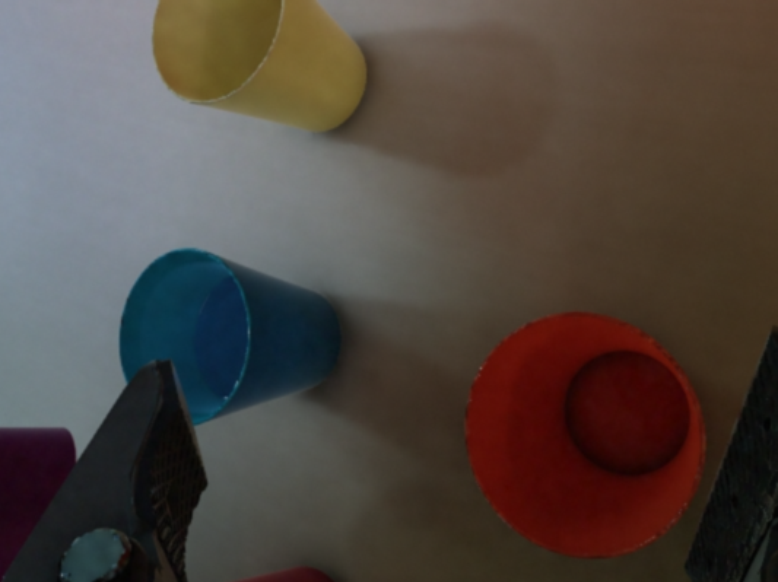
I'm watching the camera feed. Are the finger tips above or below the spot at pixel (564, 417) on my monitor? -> Above
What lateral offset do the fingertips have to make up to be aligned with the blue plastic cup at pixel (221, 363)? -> Left by 11.4 cm
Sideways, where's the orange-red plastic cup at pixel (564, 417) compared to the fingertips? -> Right by 4.5 cm
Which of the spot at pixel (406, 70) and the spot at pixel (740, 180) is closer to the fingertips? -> The spot at pixel (740, 180)
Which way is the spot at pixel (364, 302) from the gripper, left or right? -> Left
